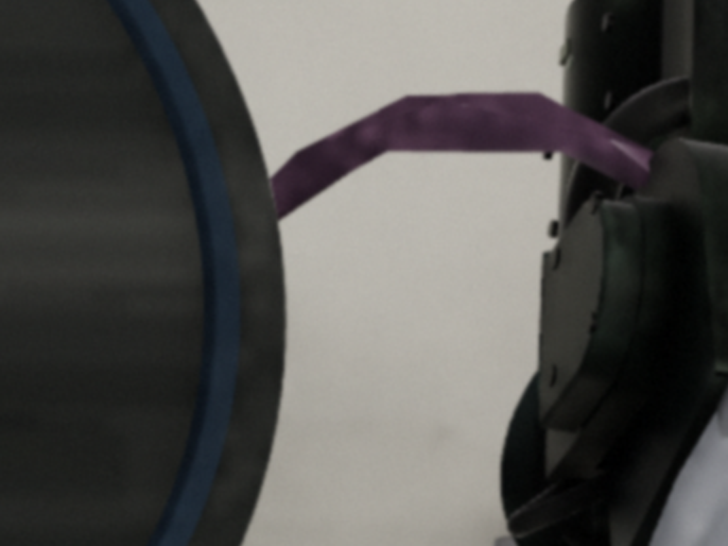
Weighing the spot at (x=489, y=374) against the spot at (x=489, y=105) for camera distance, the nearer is the spot at (x=489, y=105).
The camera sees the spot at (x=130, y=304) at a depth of 86.1 cm.
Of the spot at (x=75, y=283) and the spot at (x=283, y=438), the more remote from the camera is the spot at (x=283, y=438).
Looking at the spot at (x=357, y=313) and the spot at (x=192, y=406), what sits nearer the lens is the spot at (x=192, y=406).
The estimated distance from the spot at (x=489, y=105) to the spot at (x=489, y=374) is 28.6 cm.
